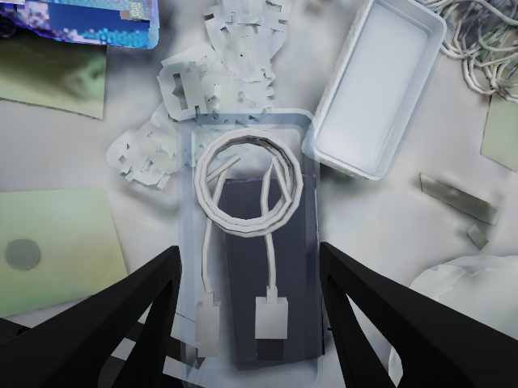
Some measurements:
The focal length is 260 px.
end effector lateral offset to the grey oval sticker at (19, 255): left: 171 mm
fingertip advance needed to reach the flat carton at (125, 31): 119 mm
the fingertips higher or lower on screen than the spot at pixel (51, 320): higher
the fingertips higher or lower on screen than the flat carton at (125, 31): lower
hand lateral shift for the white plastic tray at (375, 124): right: 98 mm
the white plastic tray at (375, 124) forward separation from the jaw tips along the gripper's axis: 107 mm
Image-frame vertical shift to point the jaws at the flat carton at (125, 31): up
